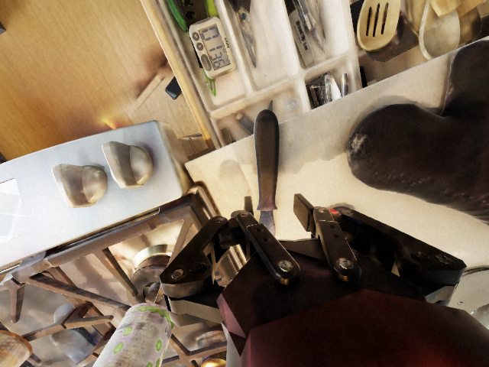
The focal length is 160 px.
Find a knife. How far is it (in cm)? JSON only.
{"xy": [266, 140], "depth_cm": 19.6}
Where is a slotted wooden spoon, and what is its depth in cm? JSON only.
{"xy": [377, 43], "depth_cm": 26.3}
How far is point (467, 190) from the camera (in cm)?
19.4
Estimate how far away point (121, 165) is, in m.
0.179
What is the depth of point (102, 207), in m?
0.210
